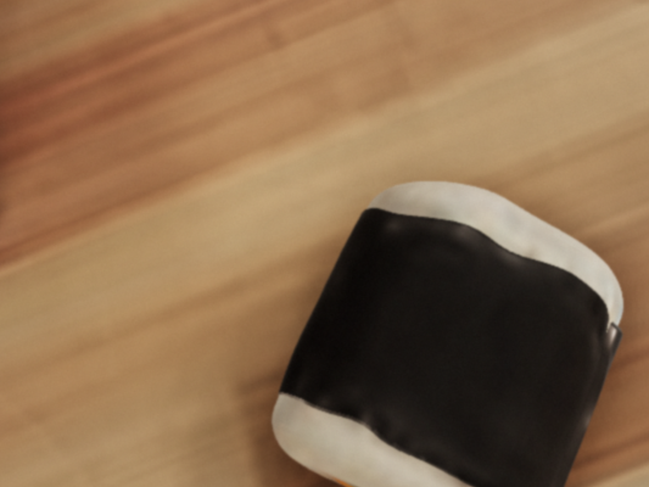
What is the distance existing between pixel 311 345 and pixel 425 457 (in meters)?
0.020

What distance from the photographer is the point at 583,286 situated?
0.145m

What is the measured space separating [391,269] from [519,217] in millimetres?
16

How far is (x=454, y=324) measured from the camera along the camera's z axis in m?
0.143

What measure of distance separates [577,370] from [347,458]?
27mm

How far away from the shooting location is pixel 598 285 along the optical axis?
0.146 meters

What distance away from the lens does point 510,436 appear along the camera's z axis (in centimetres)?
14.0

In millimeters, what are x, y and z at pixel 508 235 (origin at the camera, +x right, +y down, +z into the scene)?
(21, -1, 145)

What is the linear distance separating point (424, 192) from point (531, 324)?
0.020 meters

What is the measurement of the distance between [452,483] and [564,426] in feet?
0.049

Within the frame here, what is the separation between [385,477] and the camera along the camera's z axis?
141 millimetres

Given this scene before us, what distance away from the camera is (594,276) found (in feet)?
0.479

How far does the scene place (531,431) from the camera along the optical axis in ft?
0.464

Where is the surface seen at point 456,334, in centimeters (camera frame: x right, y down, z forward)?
(1.4, 1.0, 14.3)

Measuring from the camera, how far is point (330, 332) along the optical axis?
5.86 inches

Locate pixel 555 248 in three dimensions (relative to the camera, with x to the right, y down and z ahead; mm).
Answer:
(26, 1, 145)

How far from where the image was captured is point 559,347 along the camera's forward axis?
14.3 centimetres
